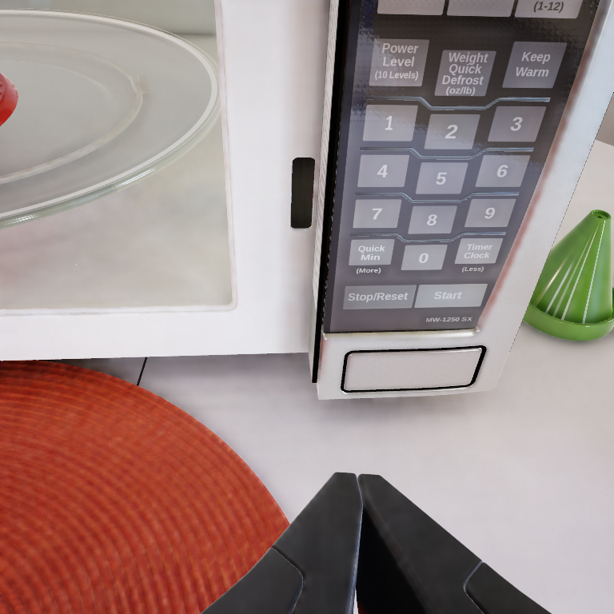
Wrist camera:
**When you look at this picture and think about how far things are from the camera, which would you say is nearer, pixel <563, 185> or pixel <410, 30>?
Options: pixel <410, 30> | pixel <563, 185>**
pixel <410, 30>

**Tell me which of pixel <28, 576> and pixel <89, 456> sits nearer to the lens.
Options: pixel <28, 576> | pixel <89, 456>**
pixel <28, 576>

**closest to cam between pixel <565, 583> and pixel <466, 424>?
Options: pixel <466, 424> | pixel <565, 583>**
pixel <565, 583>

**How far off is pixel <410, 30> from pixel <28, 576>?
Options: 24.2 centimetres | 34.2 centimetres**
24.2 centimetres

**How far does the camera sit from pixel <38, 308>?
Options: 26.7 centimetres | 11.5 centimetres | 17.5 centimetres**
26.7 centimetres

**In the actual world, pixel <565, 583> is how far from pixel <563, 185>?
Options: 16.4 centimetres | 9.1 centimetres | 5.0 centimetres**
16.4 centimetres

